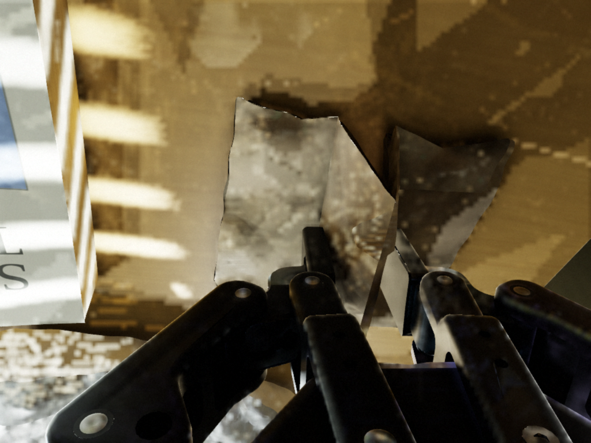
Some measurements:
Compute the depth of pixel x=2, y=166 in camera coordinates. (in metres) A rough figure will do. Use a full sentence.
From where the picture was taken, pixel x=2, y=166 is about 0.13m away.

Looking at this photo, what's the depth of pixel x=567, y=6 in metres? A rough figure will do. Use a full sentence.
The camera sees pixel x=567, y=6 at a depth of 0.12m.

depth from camera for pixel x=110, y=62
(in metres) A rough figure will do. Use a full sentence.
Pixel x=110, y=62 has a depth from the camera of 0.13m.

